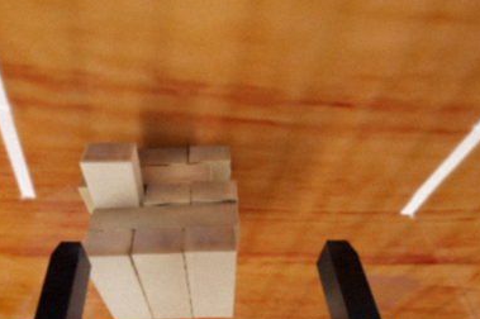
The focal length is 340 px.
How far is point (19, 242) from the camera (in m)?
0.28
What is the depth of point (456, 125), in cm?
19.5
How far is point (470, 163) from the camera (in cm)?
21.7
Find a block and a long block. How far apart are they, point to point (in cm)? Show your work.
Block: pixel (108, 250), depth ≈ 15.8 cm
Long block: pixel (103, 180), depth ≈ 16.2 cm
Difference across the image ≈ 3.3 cm
Depth difference = 16.2 - 15.8 = 0.4 cm
Distance = √(difference across the image² + depth difference²) = √(3.3² + 0.4²) = 3.3 cm
